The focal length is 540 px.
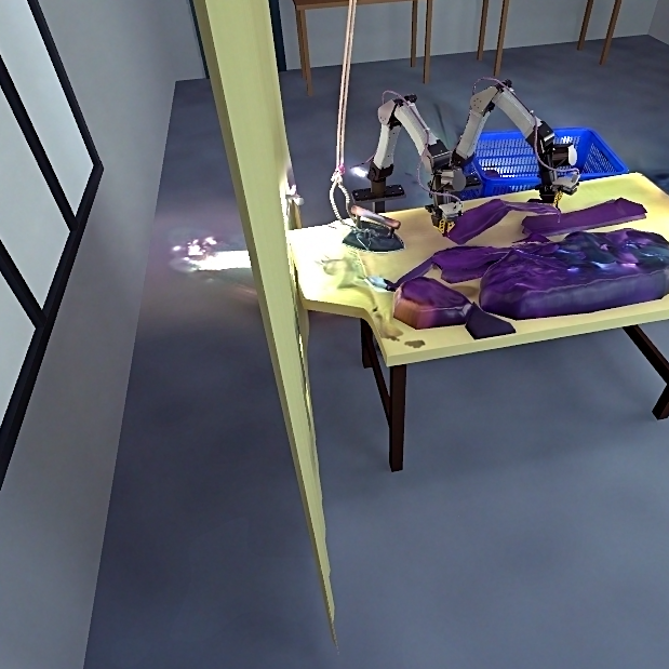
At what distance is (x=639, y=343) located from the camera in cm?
224.1

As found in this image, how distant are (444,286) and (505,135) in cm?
121.9

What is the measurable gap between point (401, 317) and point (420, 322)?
6.6 cm

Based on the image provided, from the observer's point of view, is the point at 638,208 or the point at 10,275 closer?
the point at 10,275

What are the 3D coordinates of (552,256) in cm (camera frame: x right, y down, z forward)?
(70.5, -25.0, 168.8)

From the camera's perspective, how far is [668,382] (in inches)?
82.01

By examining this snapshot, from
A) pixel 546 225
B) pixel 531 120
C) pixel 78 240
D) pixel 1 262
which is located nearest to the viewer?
pixel 1 262

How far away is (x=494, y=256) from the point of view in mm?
1758

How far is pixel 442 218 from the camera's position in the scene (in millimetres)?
1765

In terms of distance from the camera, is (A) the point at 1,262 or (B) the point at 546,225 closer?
(A) the point at 1,262

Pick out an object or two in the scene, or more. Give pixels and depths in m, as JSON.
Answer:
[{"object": "clothes iron", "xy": [385, 238], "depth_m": 1.892}, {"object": "purple cloth strip", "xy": [493, 214], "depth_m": 1.778}, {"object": "blue plastic crate", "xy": [476, 168], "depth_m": 2.259}]

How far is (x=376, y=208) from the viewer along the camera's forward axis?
216.4cm

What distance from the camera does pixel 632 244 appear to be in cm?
169.4

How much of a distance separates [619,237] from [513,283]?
1.447 ft

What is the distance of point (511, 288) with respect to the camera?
1.617 metres

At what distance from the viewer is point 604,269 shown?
1.607 metres

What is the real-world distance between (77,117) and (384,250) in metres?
1.458

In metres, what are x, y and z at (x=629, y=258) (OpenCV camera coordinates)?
(0.938, -0.240, 1.650)
